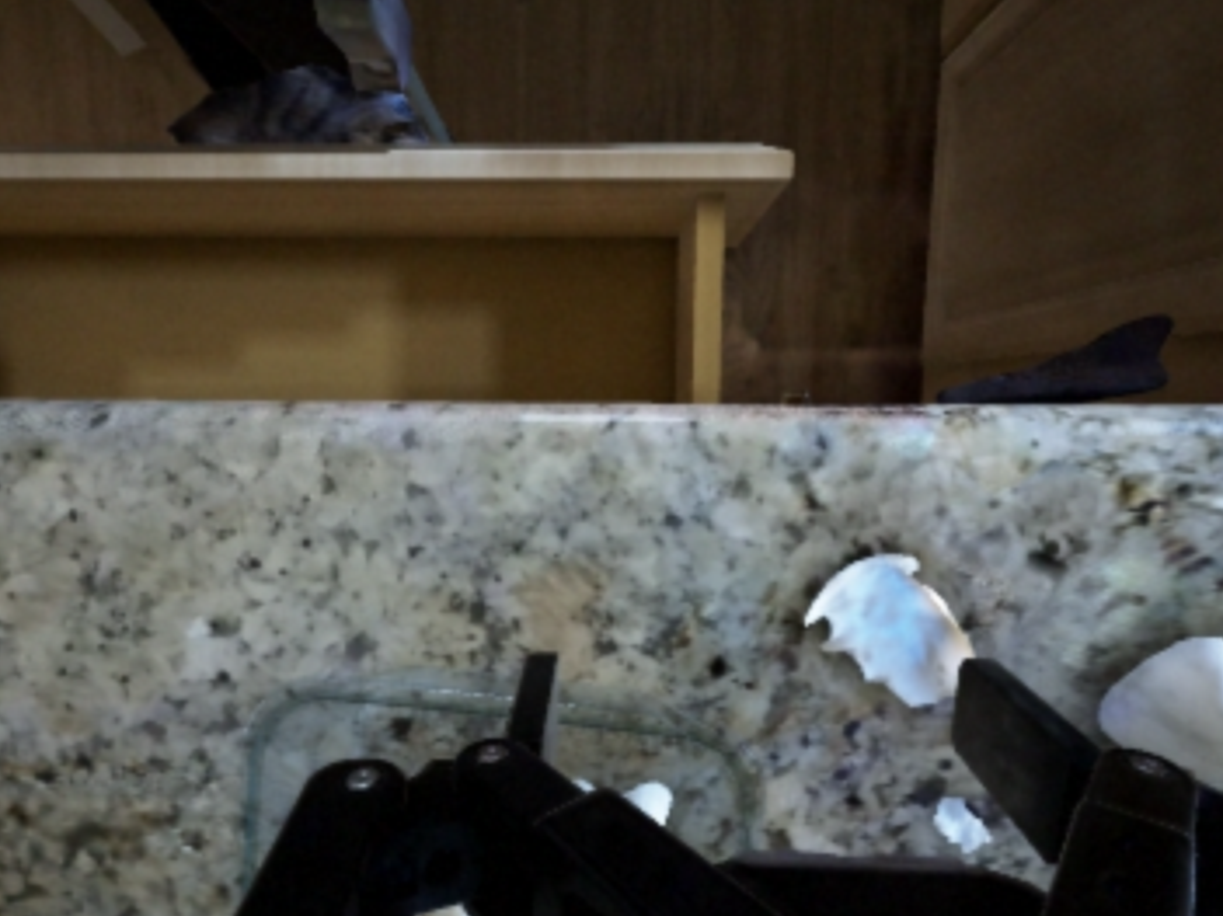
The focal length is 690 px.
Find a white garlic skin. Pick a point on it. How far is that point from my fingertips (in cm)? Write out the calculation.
Where the fingertips would meet: at (745, 669), depth ≈ 16.4 cm
White garlic skin: at (904, 649), depth ≈ 26.5 cm
Ahead = object depth − fingertip depth = 26.5 − 16.4 = 10.1 cm
Right of the fingertips ≈ 8.2 cm
Down from the fingertips ≈ 1.7 cm
Distance = √(ahead² + right² + down²) = √(10.1² + 8.2² + 1.7²) = 13.1 cm
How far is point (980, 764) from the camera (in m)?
0.140
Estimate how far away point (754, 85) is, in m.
1.086
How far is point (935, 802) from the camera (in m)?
0.275
